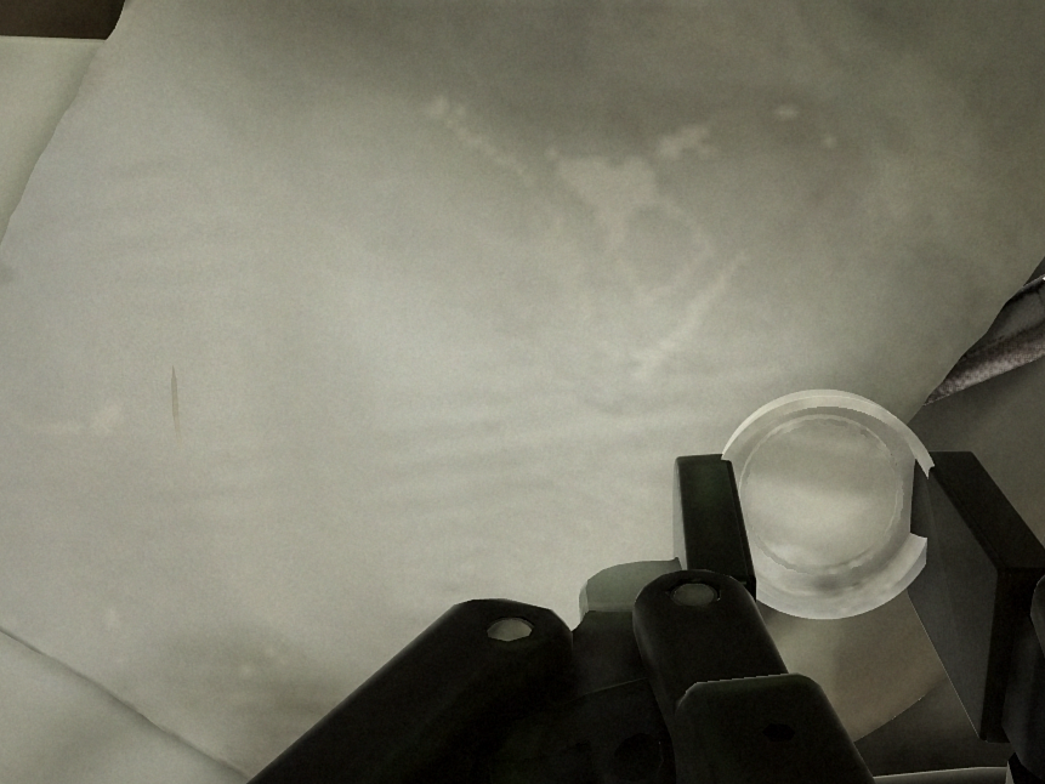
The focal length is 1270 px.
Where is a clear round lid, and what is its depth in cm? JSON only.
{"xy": [816, 489], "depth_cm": 17.1}
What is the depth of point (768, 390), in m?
0.235
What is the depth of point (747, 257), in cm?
22.9
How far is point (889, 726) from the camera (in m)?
0.294
